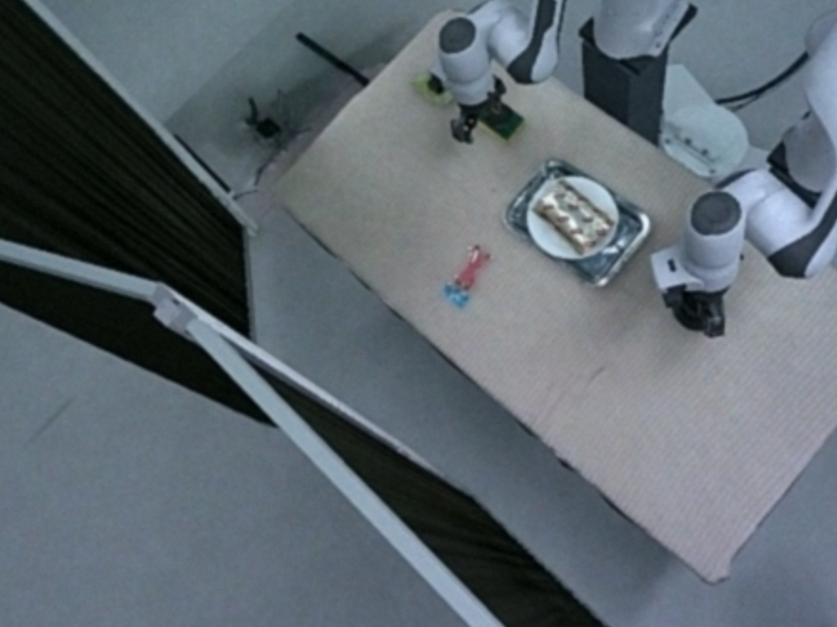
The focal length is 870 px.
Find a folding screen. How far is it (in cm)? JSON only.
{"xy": [65, 168], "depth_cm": 168.5}
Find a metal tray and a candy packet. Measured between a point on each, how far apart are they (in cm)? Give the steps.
Metal tray: at (628, 232), depth ≈ 176.4 cm
Candy packet: at (459, 295), depth ≈ 177.1 cm
Difference in the image plane ≈ 36.8 cm
Depth difference = 177.1 − 176.4 = 0.7 cm
Distance = √(difference in the image plane² + depth difference²) = √(36.8² + 0.7²) = 36.8 cm
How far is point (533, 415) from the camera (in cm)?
165.4
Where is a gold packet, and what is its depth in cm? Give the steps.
Pixel: (565, 206)
Edges: (547, 190), (600, 239)
Apparent size = √((600 − 547)² + (239 − 190)²) = 72 px
Physical size ≈ 15.2 cm
Distance from the camera = focal length × physical size / apparent size = 870 × 15.2 / 72 = 183.7 cm
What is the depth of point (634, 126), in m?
2.170
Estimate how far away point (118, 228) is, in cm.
185.0
